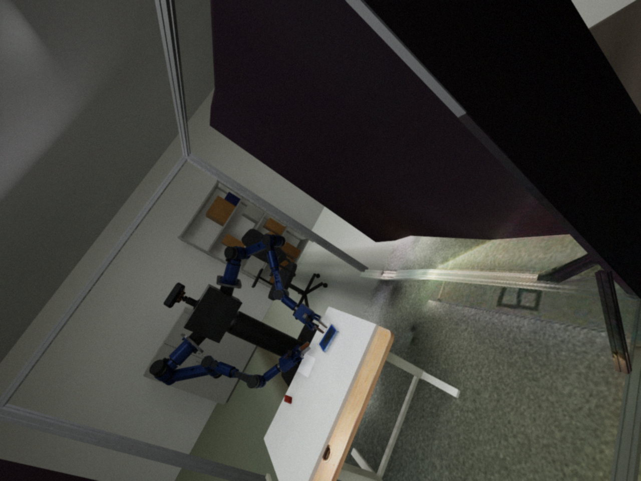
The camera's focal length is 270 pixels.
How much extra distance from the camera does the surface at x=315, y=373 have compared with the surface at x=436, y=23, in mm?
approximately 1007 millimetres
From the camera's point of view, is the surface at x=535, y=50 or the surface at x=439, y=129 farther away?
the surface at x=439, y=129
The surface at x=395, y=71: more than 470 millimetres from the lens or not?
yes
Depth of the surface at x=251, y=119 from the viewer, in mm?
approximately 1900 millimetres
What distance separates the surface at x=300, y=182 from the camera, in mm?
approximately 2379 millimetres
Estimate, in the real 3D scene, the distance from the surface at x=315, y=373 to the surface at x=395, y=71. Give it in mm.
approximately 1418 millimetres
